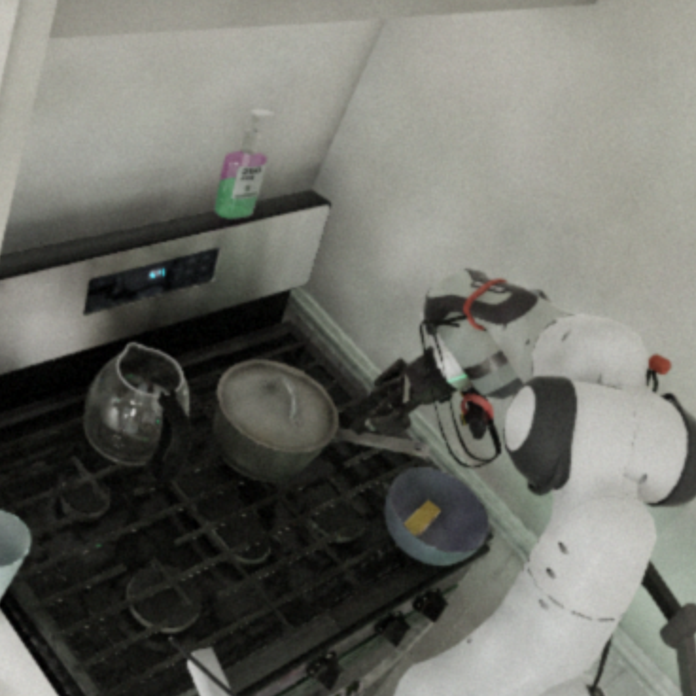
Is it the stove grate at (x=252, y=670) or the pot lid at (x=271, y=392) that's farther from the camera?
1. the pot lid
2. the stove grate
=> 1. the pot lid
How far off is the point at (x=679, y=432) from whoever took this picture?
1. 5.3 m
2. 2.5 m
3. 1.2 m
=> 3. 1.2 m
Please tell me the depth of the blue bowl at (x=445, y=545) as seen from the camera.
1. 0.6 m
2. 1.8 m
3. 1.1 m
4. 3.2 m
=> 2. 1.8 m
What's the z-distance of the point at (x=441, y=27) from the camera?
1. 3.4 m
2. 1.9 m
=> 2. 1.9 m
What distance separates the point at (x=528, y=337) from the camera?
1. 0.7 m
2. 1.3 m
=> 2. 1.3 m
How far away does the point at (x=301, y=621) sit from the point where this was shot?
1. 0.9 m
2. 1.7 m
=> 2. 1.7 m
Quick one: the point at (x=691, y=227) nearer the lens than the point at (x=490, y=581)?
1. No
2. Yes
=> 2. Yes
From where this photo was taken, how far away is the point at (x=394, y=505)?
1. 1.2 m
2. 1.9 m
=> 2. 1.9 m
